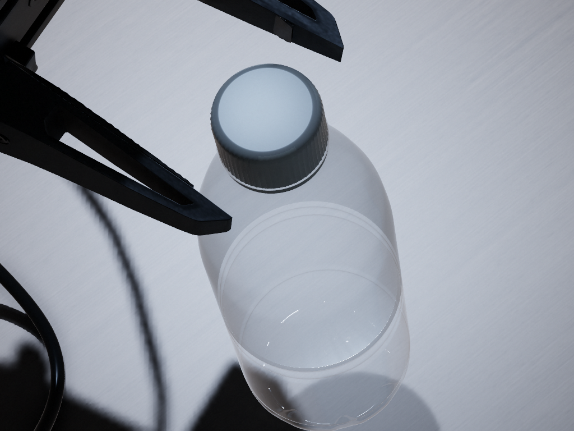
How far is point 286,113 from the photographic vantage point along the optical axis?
1.671 feet

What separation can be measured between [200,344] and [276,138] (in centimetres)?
18.9

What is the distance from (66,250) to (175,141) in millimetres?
57

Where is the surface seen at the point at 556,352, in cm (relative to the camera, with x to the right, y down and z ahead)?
(9.2, 4.6, 66.7)

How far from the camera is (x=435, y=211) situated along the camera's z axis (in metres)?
0.694

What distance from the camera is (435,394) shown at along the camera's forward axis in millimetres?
665

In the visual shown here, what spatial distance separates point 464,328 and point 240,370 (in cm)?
7.9

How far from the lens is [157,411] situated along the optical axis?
2.210 feet

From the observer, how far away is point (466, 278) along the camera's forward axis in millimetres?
682

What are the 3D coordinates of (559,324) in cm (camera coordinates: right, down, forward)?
(9.3, 3.7, 67.1)

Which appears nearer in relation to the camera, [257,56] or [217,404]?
[217,404]

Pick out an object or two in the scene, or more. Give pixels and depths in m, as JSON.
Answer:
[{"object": "black power cable", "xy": [58, 382], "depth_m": 0.679}, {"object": "clear water bottle", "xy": [323, 312], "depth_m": 0.563}]

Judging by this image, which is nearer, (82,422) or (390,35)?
(82,422)

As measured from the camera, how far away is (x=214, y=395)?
0.674 metres

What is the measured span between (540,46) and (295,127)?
0.233m

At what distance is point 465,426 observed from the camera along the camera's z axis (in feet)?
2.162

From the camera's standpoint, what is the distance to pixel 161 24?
29.15 inches
